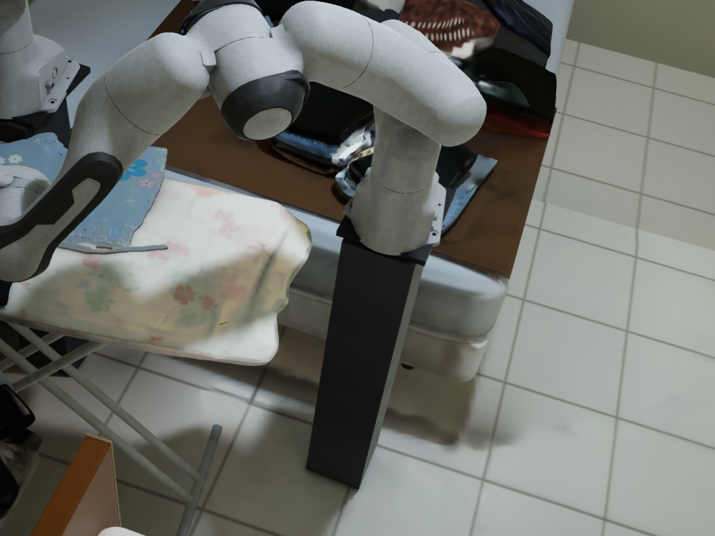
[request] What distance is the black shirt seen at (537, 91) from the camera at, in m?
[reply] 2.32
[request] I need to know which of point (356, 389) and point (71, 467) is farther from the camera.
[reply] point (356, 389)
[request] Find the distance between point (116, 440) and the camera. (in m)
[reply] 2.03
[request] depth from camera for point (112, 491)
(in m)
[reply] 1.07
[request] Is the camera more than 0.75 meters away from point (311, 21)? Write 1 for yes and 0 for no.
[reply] 1
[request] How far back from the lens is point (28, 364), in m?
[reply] 1.88
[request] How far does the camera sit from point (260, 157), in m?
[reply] 2.13
